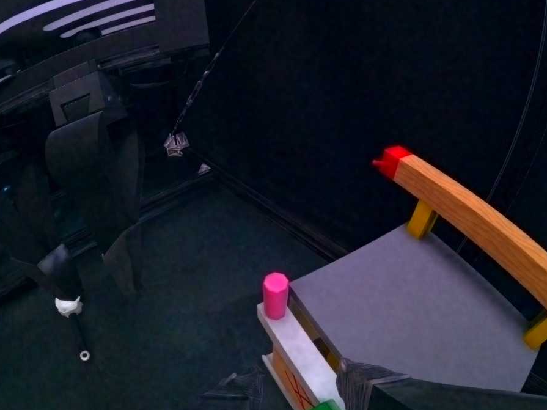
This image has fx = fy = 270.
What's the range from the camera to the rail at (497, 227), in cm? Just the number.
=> 12
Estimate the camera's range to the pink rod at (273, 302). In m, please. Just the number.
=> 0.13
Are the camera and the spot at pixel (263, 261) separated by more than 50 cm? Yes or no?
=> No.
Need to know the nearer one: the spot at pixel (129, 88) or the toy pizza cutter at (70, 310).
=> spot at pixel (129, 88)
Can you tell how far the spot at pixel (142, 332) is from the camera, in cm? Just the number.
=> 26
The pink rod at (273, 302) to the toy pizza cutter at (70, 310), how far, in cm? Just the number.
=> 29
